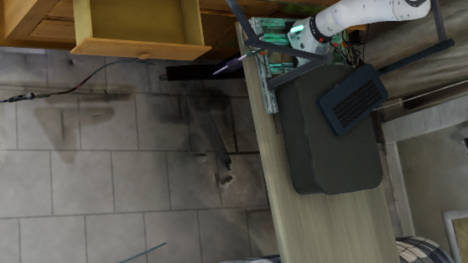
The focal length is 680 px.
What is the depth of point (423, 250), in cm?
315.9
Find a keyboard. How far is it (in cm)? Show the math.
Pixel: (358, 87)
Endpoints: (340, 82), (365, 116)
Apparent size = √((365 − 340)² + (116 − 82)²) = 42 px
Real size ≈ 17.5 cm
Depth = focal length × real size ÷ apparent size = 680 × 17.5 ÷ 42 = 283.3 cm
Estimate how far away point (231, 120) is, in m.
3.604
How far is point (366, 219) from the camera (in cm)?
289.7
